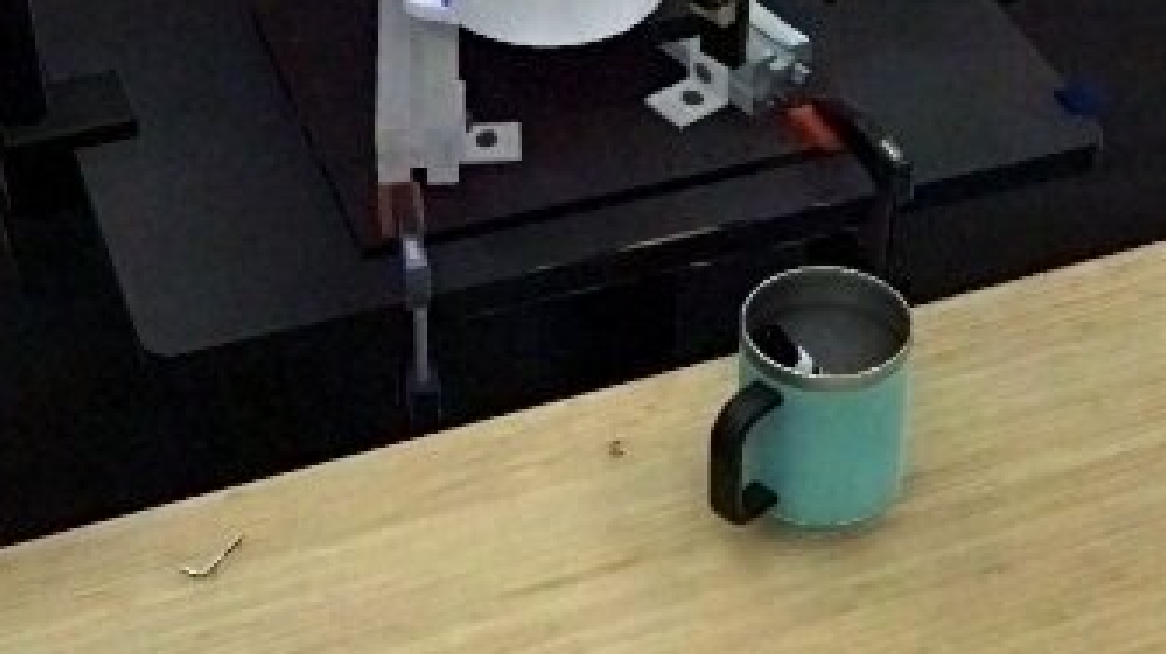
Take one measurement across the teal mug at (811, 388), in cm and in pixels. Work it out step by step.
Physical size ≈ 13.9 cm
Edges: (800, 527), (822, 266)
Size in pixels = sqrt((822 - 800)^2 + (527 - 266)^2) = 262 px
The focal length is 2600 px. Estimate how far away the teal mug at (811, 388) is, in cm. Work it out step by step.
Distance = focal length * physical size / size in pixels = 2600 * 13.9 / 262 = 137.9 cm
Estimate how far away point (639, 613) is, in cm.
133.2
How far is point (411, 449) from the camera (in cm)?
142.7
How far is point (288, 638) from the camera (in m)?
1.316
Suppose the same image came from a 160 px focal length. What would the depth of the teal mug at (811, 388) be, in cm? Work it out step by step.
Distance = focal length * physical size / size in pixels = 160 * 13.9 / 262 = 8.5 cm
